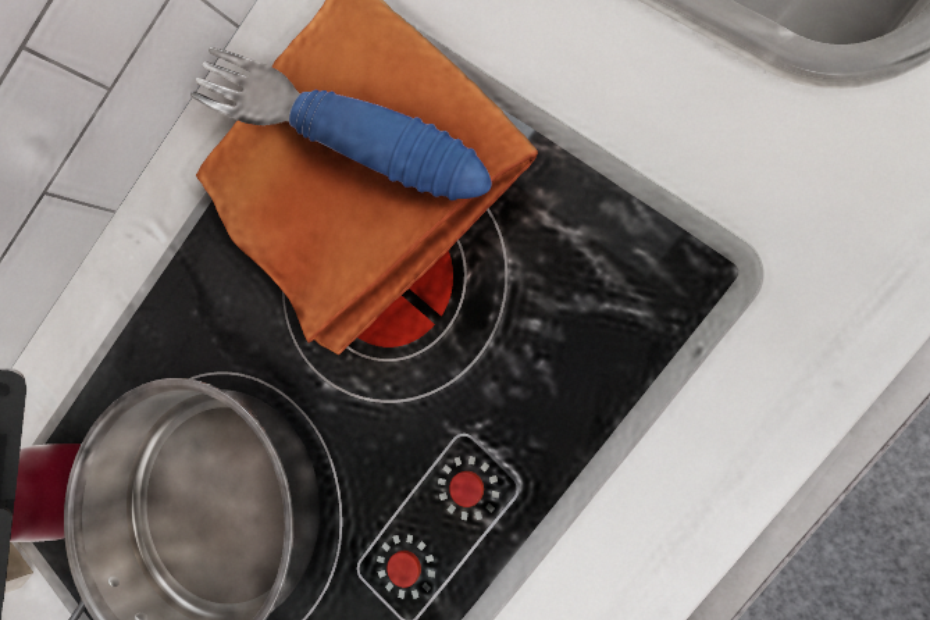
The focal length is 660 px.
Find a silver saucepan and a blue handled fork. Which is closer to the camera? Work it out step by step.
Silver saucepan: at (235, 503), depth ~ 25.7 cm
Blue handled fork: at (387, 141), depth ~ 22.6 cm
Depths: 22.6 < 25.7
Answer: blue handled fork
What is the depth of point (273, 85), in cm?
26.1
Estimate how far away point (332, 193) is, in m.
0.25
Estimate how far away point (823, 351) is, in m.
0.20
